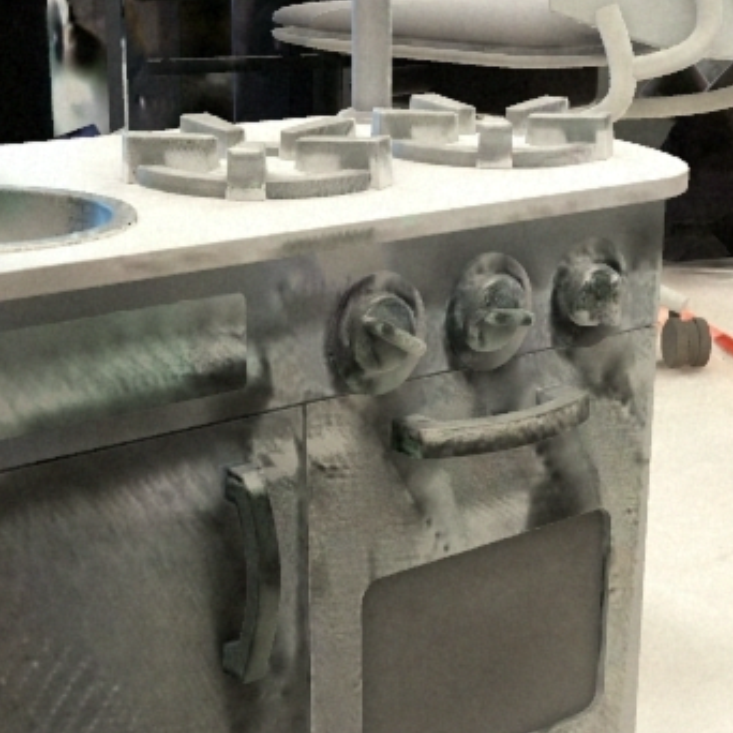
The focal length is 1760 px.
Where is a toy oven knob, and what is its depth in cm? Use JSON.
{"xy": [603, 286], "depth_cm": 92.9}
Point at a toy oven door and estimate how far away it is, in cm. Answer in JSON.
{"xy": [515, 491], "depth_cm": 95.1}
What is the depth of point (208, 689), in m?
0.839
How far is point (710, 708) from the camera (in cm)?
135.7
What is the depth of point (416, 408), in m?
0.884
